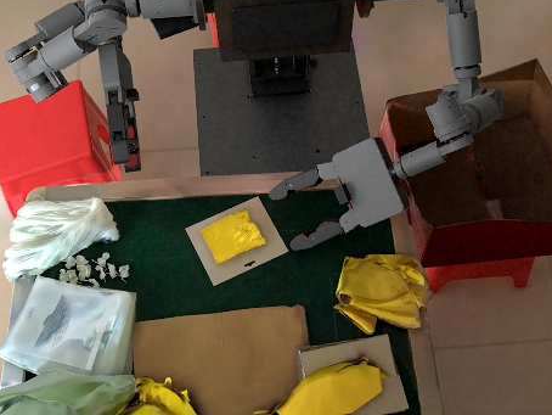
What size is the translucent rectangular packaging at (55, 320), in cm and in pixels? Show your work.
True span ≈ 19.1 cm
Opposite edges: (22, 311), (103, 333)
Span in the image = sqrt((103 - 22)^2 + (333 - 311)^2) = 84 px
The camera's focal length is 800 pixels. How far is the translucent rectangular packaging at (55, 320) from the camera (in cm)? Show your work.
Depth = focal length * true span / span in the image = 800 * 19.1 / 84 = 181.9 cm
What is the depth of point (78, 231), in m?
1.85
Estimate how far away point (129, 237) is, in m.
1.92
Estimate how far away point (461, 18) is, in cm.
184.7
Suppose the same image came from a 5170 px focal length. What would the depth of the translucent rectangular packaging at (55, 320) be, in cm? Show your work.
Depth = focal length * true span / span in the image = 5170 * 19.1 / 84 = 1175.6 cm
